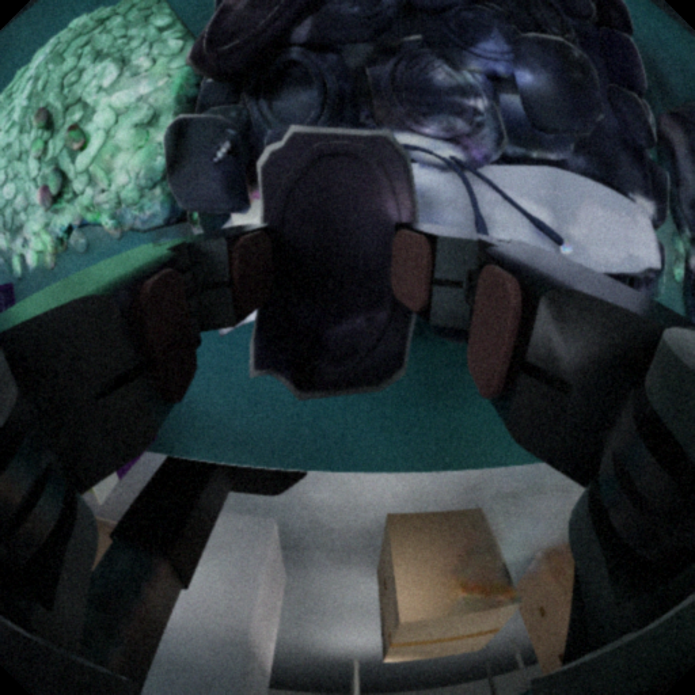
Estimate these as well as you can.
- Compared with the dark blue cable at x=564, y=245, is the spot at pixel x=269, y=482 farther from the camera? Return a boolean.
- true
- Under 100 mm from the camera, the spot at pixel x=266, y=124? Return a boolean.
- false
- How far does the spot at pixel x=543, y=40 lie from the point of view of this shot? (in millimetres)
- Estimated at 131 mm.
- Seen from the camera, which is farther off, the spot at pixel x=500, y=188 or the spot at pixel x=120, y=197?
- Probably the spot at pixel x=120, y=197.
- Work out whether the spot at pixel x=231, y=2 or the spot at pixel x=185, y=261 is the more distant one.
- The spot at pixel x=231, y=2, it's more distant.
